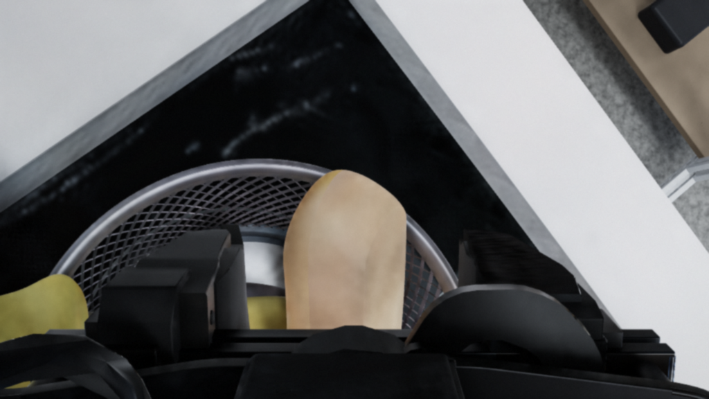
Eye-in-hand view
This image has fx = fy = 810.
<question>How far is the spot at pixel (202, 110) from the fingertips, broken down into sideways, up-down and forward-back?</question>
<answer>Left: 4.6 cm, up: 3.0 cm, forward: 7.8 cm.</answer>
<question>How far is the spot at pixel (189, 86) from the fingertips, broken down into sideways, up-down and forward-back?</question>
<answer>Left: 5.0 cm, up: 3.6 cm, forward: 8.0 cm.</answer>
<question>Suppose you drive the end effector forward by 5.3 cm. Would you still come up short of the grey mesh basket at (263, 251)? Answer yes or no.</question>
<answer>Yes.</answer>
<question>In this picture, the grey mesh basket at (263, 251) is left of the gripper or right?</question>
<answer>Left.</answer>
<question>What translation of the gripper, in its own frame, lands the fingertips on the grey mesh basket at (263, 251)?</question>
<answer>Left: 2.7 cm, down: 1.1 cm, forward: 6.7 cm.</answer>
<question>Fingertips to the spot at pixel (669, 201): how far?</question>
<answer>14.8 cm.</answer>
